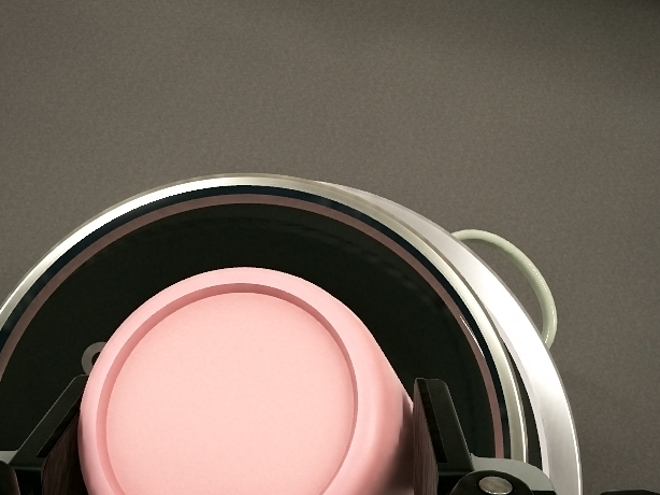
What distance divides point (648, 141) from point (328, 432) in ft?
1.485

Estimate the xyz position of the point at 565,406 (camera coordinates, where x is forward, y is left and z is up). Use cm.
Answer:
(31.3, -9.5, -6.4)

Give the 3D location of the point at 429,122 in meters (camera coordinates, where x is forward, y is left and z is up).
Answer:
(0.514, -0.066, 0.083)

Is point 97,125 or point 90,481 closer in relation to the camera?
point 90,481

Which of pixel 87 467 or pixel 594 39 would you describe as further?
pixel 594 39

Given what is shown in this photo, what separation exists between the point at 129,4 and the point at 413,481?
452 mm

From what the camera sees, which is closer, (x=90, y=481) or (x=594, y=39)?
(x=90, y=481)

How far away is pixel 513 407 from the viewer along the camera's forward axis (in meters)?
0.238

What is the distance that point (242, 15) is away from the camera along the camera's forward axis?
529 millimetres

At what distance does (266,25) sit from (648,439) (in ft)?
1.174

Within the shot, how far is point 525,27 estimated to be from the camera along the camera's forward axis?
0.541 meters

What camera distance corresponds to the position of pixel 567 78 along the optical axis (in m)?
0.531

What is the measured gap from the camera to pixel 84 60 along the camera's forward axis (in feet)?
1.677

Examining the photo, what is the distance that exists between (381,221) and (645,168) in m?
0.334

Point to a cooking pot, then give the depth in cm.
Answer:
[510, 254], 36.7 cm

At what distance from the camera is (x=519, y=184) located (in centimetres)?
50.5

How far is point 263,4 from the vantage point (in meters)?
0.533

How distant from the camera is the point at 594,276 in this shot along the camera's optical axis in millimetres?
489
